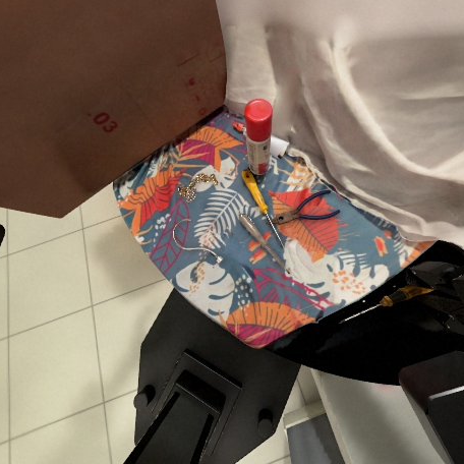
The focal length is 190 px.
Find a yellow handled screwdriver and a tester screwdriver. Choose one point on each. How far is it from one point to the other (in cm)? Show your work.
Yellow handled screwdriver: at (249, 181), depth ≈ 34.9 cm
Tester screwdriver: at (261, 239), depth ≈ 32.4 cm
Gap across the image ≈ 10.6 cm
Depth gap = 34.9 - 32.4 = 2.5 cm
Total distance = √(gap across the image² + depth gap²) = √(10.6² + 2.5²) = 10.9 cm
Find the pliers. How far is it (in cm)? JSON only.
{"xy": [288, 215], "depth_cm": 33.6}
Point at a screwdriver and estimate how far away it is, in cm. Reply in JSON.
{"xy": [401, 293], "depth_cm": 28.2}
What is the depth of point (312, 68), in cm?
25.4
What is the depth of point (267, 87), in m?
0.332
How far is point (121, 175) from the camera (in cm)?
37.5
